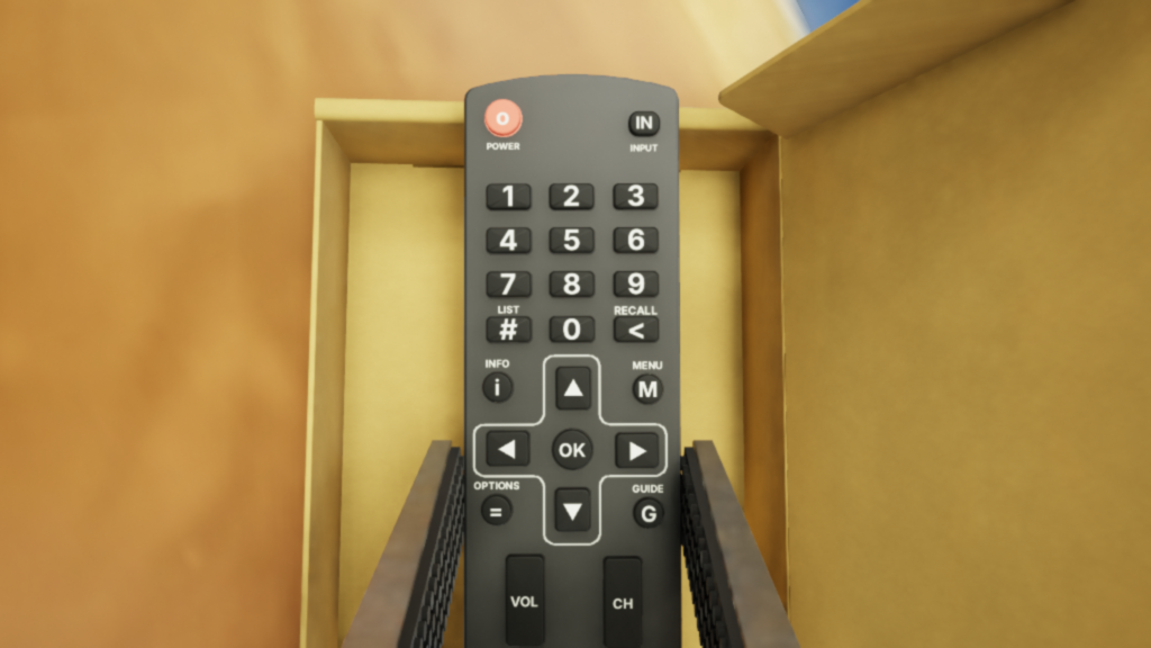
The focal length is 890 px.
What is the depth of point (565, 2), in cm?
27.5
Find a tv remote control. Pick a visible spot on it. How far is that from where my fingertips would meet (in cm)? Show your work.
Where the fingertips would meet: at (572, 481), depth ≈ 20.4 cm
Tv remote control: at (529, 143), depth ≈ 20.0 cm
Forward = object depth − fingertip depth = 20.0 − 20.4 = -0.4 cm
Right of the fingertips ≈ -0.9 cm
Down from the fingertips ≈ -7.6 cm
Distance = √(forward² + right² + down²) = √((-0.4)² + (-0.9)² + (-7.6)²) = 7.7 cm
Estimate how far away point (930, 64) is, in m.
0.177
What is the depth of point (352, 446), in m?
0.255
